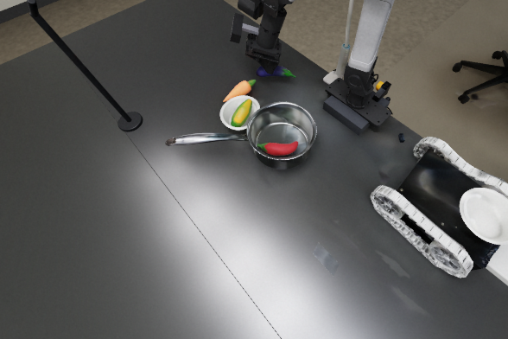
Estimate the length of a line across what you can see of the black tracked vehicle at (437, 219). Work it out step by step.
Real size ≈ 23.8 cm
Edges: (413, 246), (482, 171)
Size in the image = sqrt((482 - 413)^2 + (246 - 171)^2) = 102 px
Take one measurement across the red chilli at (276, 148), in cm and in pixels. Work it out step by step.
Real size ≈ 9.5 cm
Edges: (262, 149), (297, 147)
Size in the image = sqrt((297 - 262)^2 + (149 - 147)^2) = 35 px
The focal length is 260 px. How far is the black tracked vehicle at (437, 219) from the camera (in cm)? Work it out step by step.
Depth = focal length * real size / size in the image = 260 * 23.8 / 102 = 60.7 cm
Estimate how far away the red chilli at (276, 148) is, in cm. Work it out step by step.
Depth = focal length * real size / size in the image = 260 * 9.5 / 35 = 70.6 cm
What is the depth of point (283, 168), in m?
0.689
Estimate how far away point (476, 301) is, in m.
0.548
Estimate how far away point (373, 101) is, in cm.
77.0
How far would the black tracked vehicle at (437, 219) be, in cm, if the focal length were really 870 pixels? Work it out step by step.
Depth = focal length * real size / size in the image = 870 * 23.8 / 102 = 203.0 cm
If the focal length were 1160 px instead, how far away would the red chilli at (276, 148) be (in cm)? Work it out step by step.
Depth = focal length * real size / size in the image = 1160 * 9.5 / 35 = 314.9 cm
